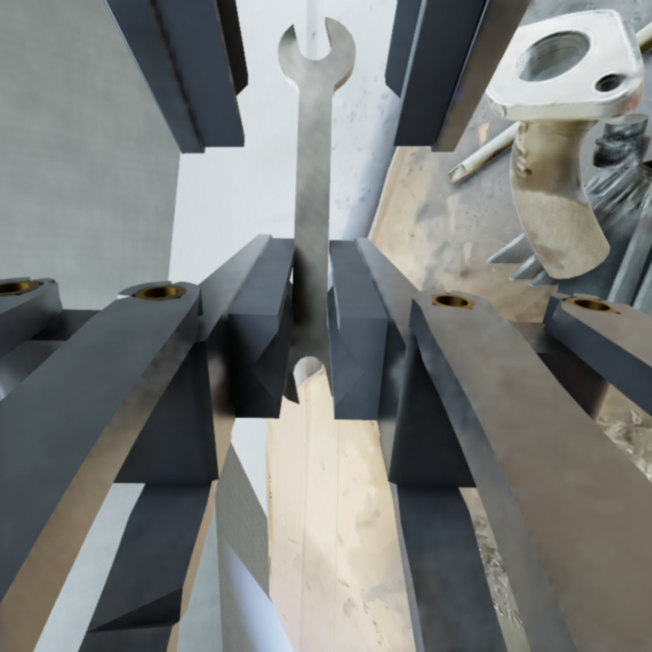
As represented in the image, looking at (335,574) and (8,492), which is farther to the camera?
(335,574)

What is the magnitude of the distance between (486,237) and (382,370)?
0.328m

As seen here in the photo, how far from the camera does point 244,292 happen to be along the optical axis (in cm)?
6.8

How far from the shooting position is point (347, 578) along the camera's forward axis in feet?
1.854

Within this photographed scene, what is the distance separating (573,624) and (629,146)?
0.668ft

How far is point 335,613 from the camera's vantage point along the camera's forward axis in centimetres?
59.8

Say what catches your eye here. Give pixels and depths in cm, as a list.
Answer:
- silver open end wrench (305, 294): 10.5 cm

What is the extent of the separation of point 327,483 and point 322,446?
0.057 metres

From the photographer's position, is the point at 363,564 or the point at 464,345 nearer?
the point at 464,345

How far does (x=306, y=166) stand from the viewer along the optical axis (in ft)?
0.357

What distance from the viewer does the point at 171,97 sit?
61 mm

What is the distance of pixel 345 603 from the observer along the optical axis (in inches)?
22.58

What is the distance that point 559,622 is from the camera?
1.5cm

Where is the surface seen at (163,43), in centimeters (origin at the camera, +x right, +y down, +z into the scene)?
(-2.3, -3.9, 5.4)

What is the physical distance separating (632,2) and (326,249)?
0.314 meters

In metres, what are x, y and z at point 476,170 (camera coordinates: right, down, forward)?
(0.135, -0.140, 0.347)

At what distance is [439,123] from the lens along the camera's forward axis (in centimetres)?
6.8

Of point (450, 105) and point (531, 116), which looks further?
point (531, 116)
